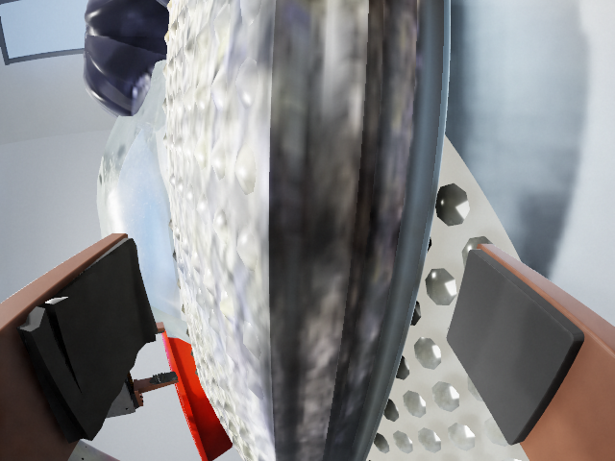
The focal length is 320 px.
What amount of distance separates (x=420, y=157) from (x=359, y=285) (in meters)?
0.037

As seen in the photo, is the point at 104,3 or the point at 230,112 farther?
the point at 104,3

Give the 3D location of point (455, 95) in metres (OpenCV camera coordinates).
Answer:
(0.049, -0.045, 0.090)

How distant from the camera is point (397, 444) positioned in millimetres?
122

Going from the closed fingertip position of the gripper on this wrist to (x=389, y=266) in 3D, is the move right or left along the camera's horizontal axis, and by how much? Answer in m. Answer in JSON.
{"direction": "right", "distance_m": 0.023}

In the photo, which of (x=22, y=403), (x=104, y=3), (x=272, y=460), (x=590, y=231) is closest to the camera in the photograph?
(x=22, y=403)

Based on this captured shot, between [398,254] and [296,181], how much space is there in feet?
0.139

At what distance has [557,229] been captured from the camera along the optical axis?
0.222 ft

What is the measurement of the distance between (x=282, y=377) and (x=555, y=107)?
0.104 m

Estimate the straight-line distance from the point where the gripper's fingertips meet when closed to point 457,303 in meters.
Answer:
0.037

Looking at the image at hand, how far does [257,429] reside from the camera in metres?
0.102

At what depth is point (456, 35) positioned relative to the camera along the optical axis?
83mm

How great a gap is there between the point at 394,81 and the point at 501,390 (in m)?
0.069

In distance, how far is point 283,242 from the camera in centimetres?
6.3

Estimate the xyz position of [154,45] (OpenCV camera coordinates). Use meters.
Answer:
(-0.357, -0.430, 0.586)

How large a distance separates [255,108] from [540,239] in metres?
0.083

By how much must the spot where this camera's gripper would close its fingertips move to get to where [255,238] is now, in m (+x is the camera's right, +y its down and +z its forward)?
(-0.010, -0.013, 0.001)

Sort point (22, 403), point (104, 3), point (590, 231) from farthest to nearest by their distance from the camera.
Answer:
point (104, 3)
point (590, 231)
point (22, 403)

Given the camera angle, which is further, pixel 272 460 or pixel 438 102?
pixel 272 460

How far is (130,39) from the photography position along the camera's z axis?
0.566 meters

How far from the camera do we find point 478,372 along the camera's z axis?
0.181ft

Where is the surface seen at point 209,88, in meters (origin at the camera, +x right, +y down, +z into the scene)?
(-0.028, -0.041, 0.082)

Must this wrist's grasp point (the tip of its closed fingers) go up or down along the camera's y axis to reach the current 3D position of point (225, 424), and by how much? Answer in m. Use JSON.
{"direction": "down", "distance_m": 0.102}

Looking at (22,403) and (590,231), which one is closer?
(22,403)

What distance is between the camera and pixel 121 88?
559 mm

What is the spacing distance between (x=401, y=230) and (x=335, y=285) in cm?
2.8

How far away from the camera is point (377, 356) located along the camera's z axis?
101mm
